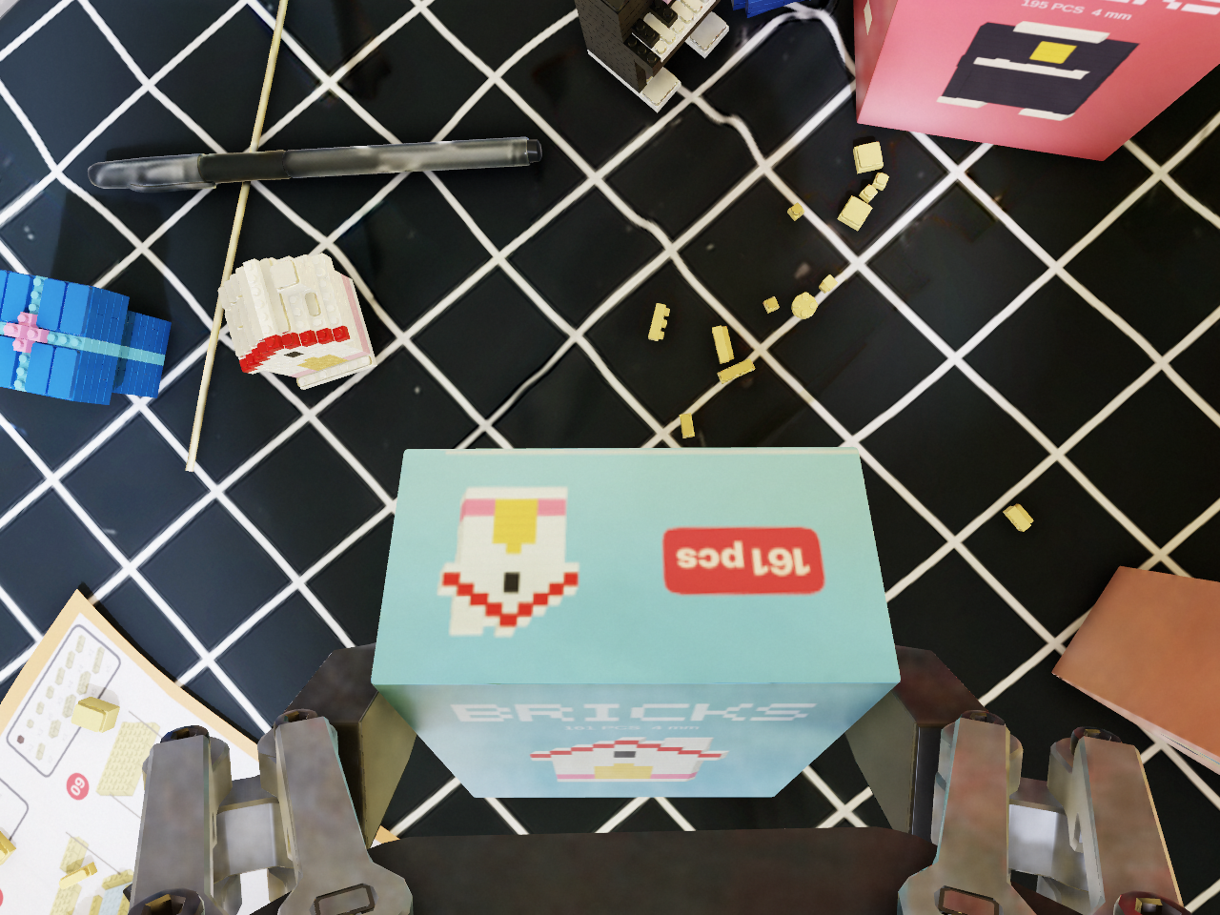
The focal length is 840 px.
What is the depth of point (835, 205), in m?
0.27
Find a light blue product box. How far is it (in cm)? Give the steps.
Position in the image: (684, 655)
Endpoints: (379, 623), (890, 621)
Apparent size = sqrt((890 - 379)**2 + (623 - 621)**2) = 511 px
Physical size ~ 7.8 cm
Depth = focal length * physical size / apparent size = 840 * 7.8 / 511 = 12.8 cm
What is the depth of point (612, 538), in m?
0.14
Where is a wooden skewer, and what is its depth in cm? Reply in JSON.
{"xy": [196, 427], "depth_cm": 29.3}
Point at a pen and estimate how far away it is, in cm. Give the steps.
Position in the image: (134, 179)
Endpoints: (89, 179), (541, 147)
Apparent size = sqrt((541 - 89)**2 + (179 - 147)**2) = 453 px
Physical size ~ 15.5 cm
Depth = focal length * physical size / apparent size = 840 * 15.5 / 453 = 28.7 cm
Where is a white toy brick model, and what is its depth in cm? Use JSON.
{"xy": [265, 303], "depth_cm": 24.7}
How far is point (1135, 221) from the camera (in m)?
0.26
